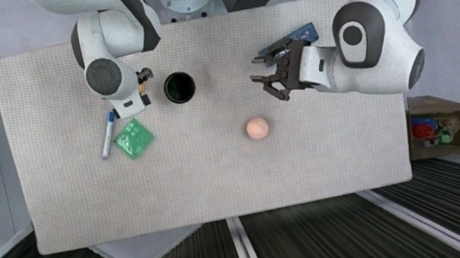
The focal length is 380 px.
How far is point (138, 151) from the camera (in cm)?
112.0
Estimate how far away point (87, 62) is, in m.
0.726
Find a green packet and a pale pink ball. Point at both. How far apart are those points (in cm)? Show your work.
Green packet: at (131, 136), depth ≈ 111.4 cm
Pale pink ball: at (255, 131), depth ≈ 107.2 cm
Offset across the image ≈ 35.9 cm
Depth offset = 111.4 - 107.2 = 4.2 cm
Distance = √(offset across the image² + depth offset²) = √(35.9² + 4.2²) = 36.1 cm
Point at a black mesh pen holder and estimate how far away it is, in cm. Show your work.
Location: (176, 84)
Edges: (179, 71), (179, 103)
Size in pixels = 103 - 71 = 32 px
True size ≈ 8.6 cm
Distance from the camera = focal length · true size / size in pixels = 380 · 8.6 / 32 = 102.1 cm
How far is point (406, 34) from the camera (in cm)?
60.6
